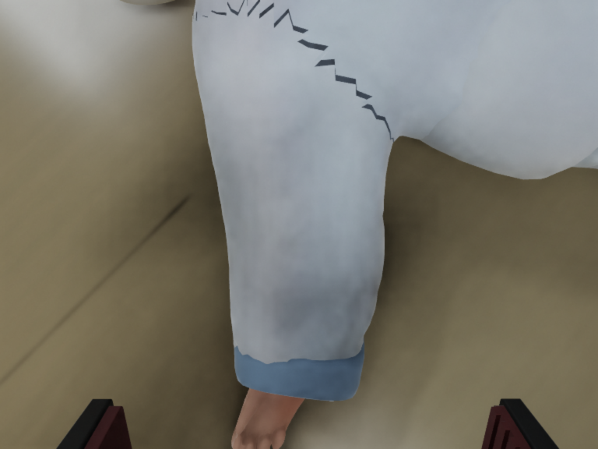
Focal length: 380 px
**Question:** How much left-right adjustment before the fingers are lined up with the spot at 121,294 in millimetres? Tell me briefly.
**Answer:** 91mm left.

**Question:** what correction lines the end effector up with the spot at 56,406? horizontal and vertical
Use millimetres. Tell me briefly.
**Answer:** Approximately 119mm left and 65mm down.

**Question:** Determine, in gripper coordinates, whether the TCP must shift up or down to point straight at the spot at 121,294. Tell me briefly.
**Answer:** The gripper should go down.

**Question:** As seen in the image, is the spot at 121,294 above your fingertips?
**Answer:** Yes.

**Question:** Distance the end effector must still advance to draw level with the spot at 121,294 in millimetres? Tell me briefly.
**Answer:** 82mm or so.

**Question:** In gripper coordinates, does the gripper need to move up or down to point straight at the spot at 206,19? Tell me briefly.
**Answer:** Shift up.

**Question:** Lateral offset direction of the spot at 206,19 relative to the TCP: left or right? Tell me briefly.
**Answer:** Left!

